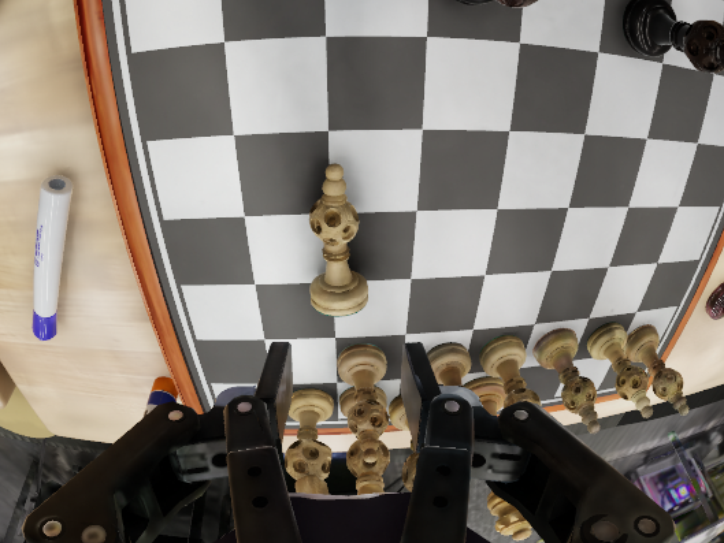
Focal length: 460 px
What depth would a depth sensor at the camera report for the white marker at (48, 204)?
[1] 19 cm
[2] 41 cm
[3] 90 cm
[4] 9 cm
[1] 19 cm
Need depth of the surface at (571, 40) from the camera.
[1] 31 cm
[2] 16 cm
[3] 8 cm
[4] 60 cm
[2] 16 cm
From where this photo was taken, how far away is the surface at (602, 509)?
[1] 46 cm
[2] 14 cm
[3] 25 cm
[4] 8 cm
[4] 8 cm
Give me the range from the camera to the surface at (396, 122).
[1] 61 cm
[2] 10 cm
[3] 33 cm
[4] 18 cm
[4] 18 cm
